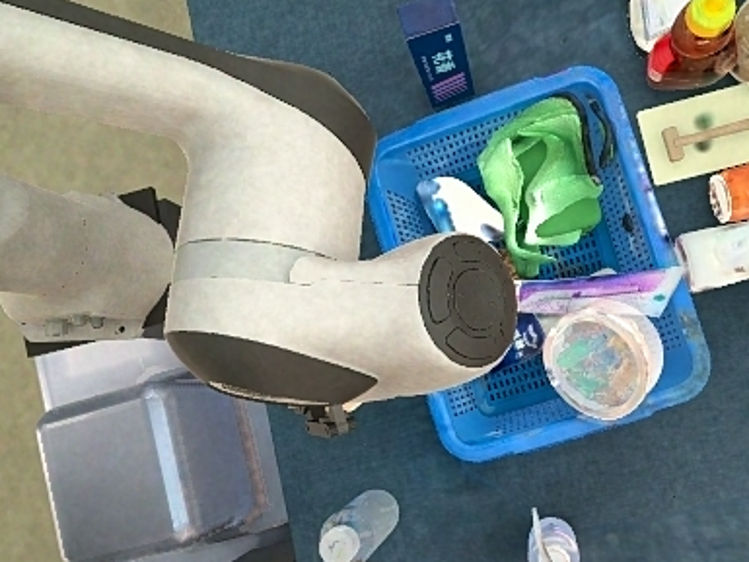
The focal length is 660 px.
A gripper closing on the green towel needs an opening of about 0.104 m.
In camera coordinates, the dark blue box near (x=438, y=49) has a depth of 0.659 m.
